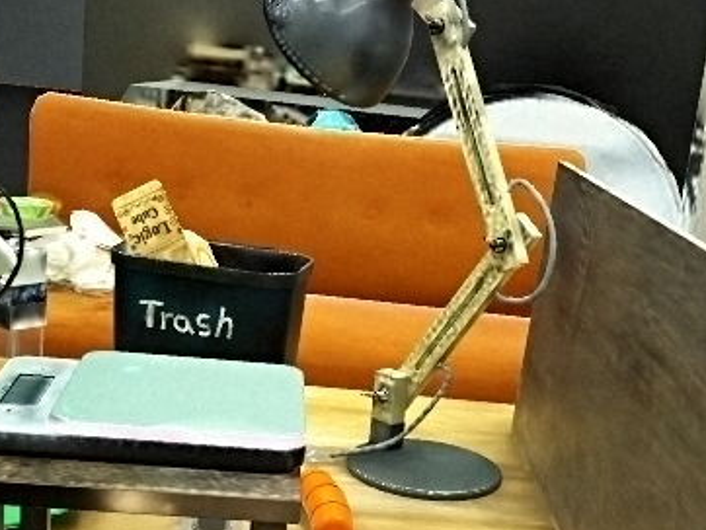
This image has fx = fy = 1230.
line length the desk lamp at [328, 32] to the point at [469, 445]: 43.5 centimeters
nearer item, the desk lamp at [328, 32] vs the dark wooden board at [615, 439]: The dark wooden board
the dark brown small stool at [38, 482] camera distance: 66.8 centimeters
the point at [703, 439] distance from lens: 71.7 centimeters
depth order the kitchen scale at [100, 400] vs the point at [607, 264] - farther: The point at [607, 264]
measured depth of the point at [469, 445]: 125.3 centimeters
